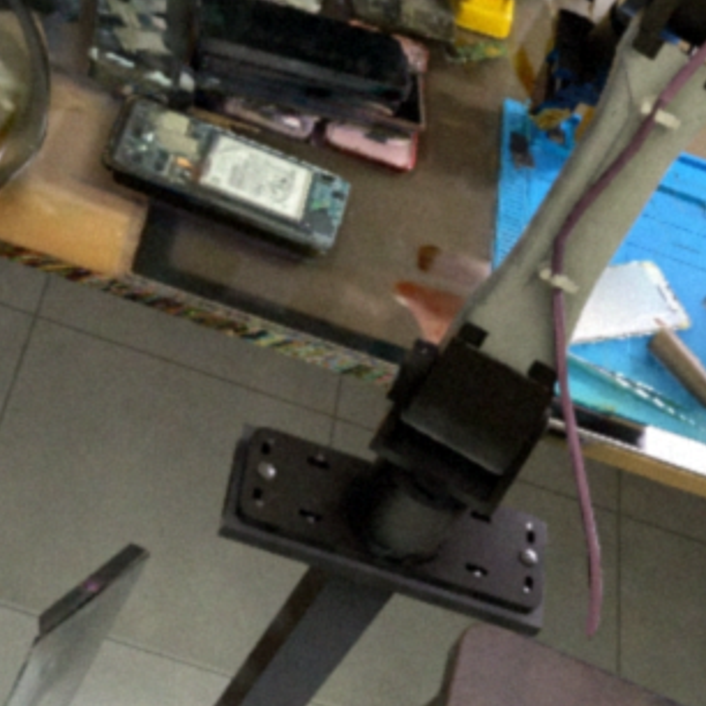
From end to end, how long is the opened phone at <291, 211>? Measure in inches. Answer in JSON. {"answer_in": 6.8}
